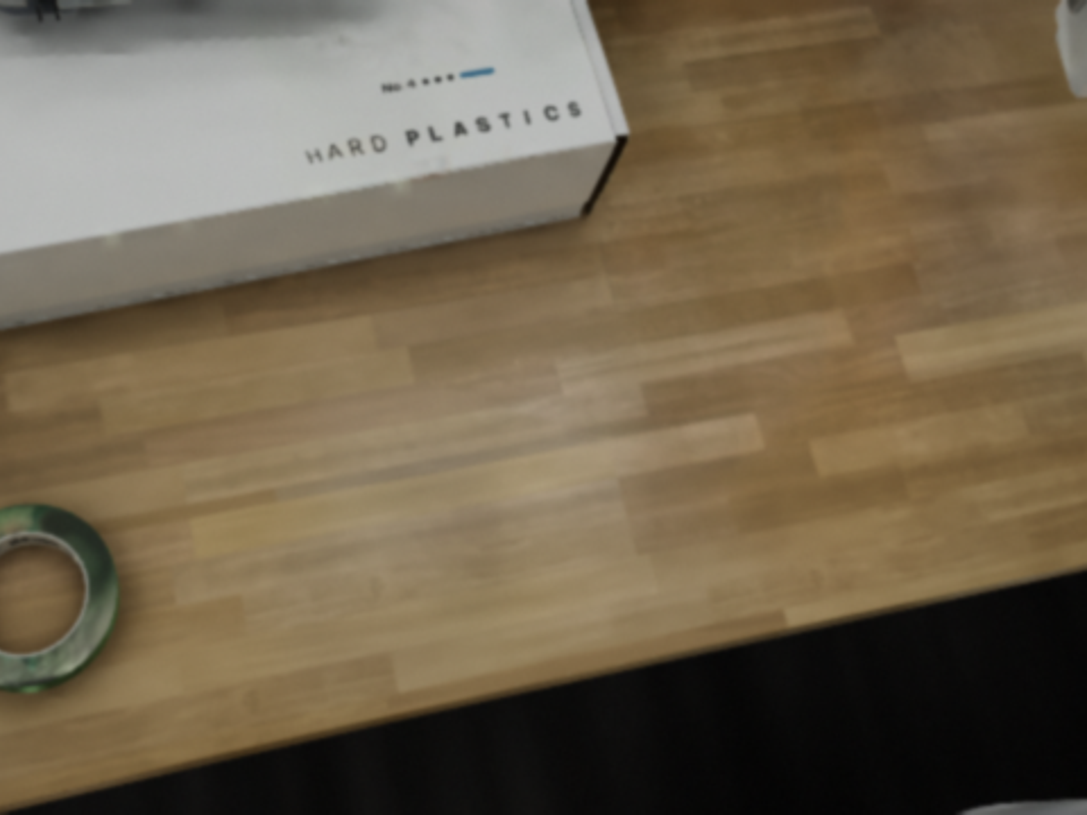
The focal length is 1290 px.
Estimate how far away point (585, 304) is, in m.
0.90
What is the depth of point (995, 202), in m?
0.97
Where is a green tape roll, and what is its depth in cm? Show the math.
Position in the image: (37, 678)
Endpoints: (26, 505), (26, 692)
Size in the image = 692 - 505 = 187 px
True size ≈ 11.1 cm
Distance = focal length × true size / size in the image = 1290 × 11.1 / 187 = 76.6 cm
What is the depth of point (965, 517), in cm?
88.7
